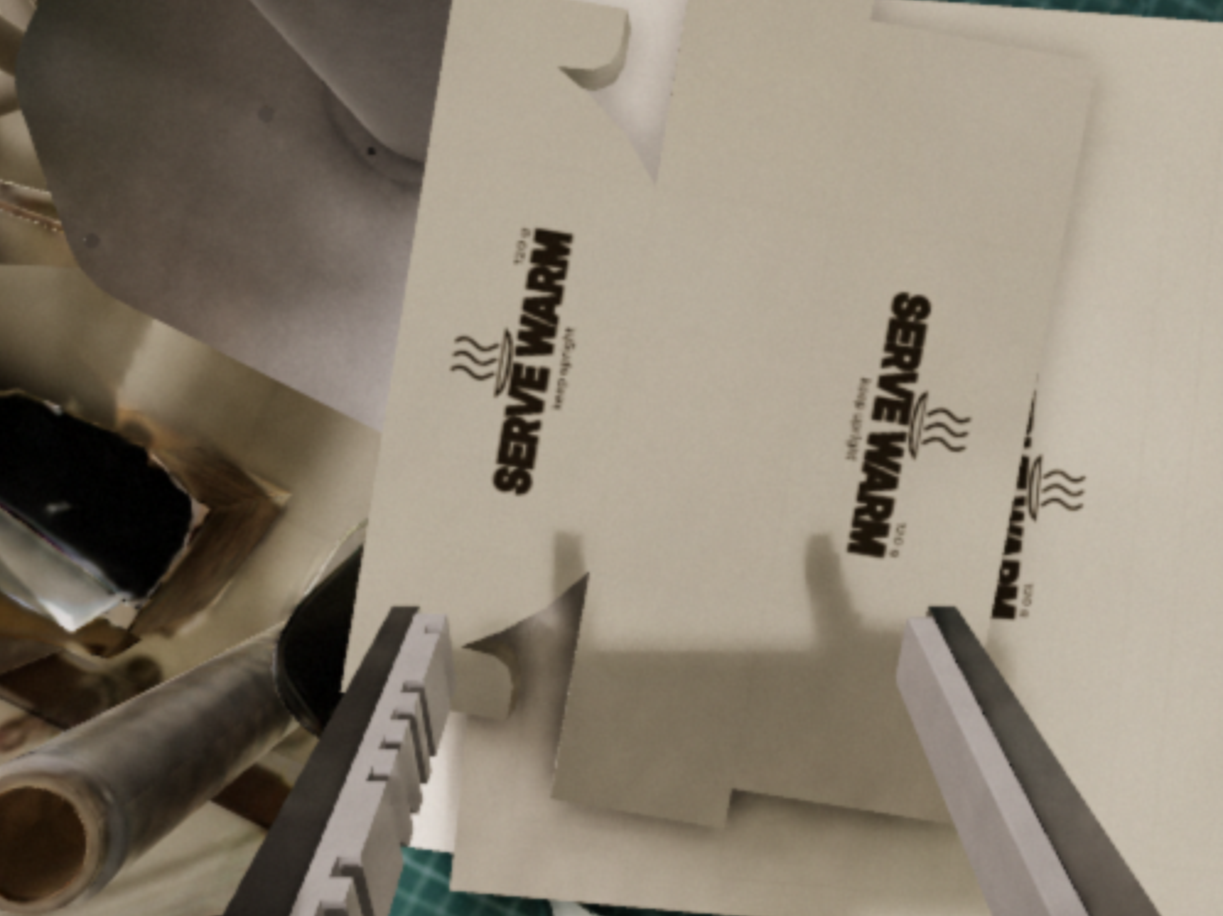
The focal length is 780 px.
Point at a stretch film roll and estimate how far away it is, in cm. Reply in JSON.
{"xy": [178, 762], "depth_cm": 58.3}
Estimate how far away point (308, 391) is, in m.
0.638
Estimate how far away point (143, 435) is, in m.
1.025
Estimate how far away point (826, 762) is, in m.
0.222
